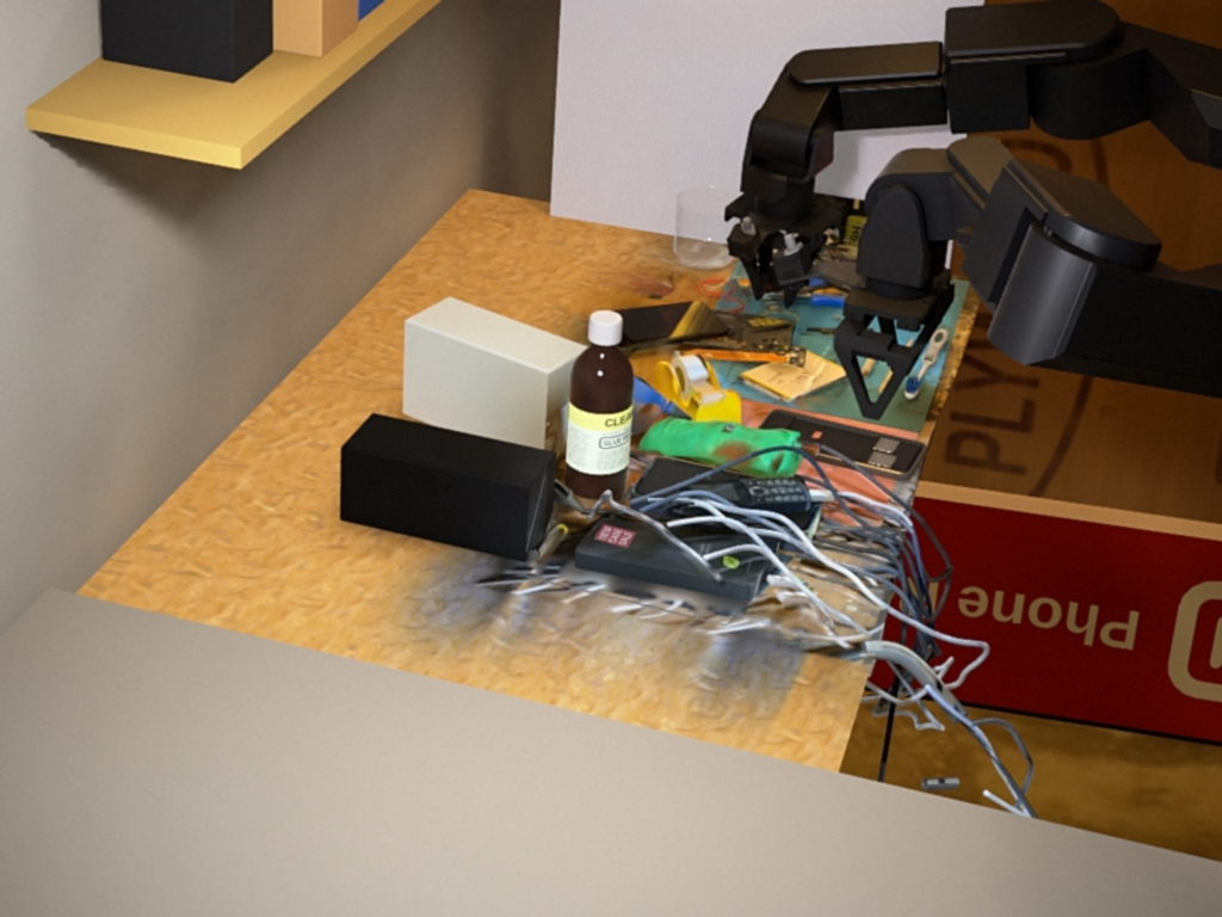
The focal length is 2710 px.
Tell me the width of the black rectangular box @ <387, 473> in the real world. Use a full sentence. -> The span of the black rectangular box @ <387, 473> from edge to edge is 0.10 m.
Actual length of the black rectangular box @ <387, 473>, please. Use a full sentence. -> The actual length of the black rectangular box @ <387, 473> is close to 0.19 m.
Judging from the image, how far is the black rectangular box @ <387, 473> from the dark glossy phone cover @ <690, 322>? Use a full sentence. -> Going straight from the black rectangular box @ <387, 473> to the dark glossy phone cover @ <690, 322> covers 0.50 m.
